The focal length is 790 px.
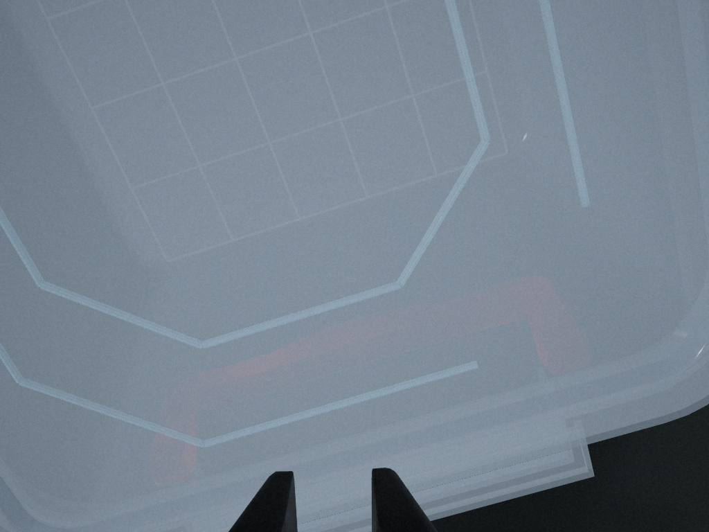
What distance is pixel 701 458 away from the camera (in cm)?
26.6

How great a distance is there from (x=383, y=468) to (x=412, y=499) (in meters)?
0.012

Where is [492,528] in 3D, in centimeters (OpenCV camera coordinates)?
(4.8, 9.2, 27.7)

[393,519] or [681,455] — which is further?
[681,455]

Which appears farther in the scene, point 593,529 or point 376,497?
point 593,529

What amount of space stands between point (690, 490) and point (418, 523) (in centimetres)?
21.7

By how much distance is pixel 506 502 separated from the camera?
27.1cm

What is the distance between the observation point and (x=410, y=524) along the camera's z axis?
0.299 feet

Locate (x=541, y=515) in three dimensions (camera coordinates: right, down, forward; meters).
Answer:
(0.065, 0.087, 0.275)

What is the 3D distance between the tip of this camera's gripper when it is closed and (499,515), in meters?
0.175

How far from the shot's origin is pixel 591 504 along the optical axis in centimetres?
27.4

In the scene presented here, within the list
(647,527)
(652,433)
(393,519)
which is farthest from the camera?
(647,527)

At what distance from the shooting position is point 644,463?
0.872 ft

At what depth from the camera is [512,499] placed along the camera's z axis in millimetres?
271

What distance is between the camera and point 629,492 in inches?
10.70

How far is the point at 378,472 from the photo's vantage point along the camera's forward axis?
0.358 feet

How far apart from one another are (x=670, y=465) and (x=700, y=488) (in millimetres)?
17

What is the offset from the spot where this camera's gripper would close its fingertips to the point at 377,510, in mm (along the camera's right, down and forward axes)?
(6, -5, -19)

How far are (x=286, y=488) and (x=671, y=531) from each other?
0.225 meters

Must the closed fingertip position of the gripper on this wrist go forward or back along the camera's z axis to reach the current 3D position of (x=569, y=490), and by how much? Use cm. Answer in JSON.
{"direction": "forward", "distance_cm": 15.5}

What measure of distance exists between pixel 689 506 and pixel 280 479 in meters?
0.219

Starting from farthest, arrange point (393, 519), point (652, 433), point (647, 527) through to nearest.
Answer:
point (647, 527) → point (652, 433) → point (393, 519)

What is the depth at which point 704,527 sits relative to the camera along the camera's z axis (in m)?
0.281

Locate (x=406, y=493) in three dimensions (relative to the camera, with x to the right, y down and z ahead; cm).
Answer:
(0.7, 2.9, 10.1)

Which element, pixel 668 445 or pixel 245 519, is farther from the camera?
pixel 668 445
